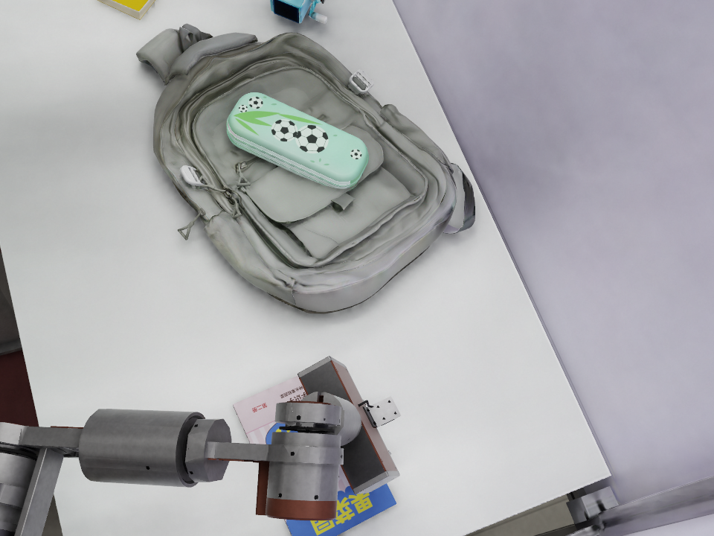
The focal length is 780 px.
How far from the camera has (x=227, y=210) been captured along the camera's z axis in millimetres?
1099

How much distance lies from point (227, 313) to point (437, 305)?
0.996 ft

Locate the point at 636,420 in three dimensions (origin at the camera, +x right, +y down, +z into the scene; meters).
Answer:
(0.362, 0.197, 0.996)

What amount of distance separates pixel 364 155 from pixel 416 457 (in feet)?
1.423

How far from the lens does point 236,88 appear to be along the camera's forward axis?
1176mm

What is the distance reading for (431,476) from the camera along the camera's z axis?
103.5 cm

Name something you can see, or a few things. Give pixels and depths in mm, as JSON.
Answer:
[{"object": "green pencil case", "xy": [346, 154], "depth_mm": 1134}, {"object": "grey backpack", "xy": [298, 246], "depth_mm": 1101}]

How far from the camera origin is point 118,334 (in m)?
1.045

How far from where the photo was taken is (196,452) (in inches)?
29.05

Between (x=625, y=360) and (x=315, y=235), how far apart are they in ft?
1.473

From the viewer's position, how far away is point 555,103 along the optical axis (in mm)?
988

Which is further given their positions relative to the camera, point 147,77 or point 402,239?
point 147,77

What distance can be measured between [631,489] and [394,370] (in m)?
0.361

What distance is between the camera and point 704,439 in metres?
0.877

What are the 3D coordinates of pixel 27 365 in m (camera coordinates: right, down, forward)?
(-0.419, 0.123, 1.008)

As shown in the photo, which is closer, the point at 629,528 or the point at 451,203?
the point at 629,528

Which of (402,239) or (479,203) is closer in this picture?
(402,239)

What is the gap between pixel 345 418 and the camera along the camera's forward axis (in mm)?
788
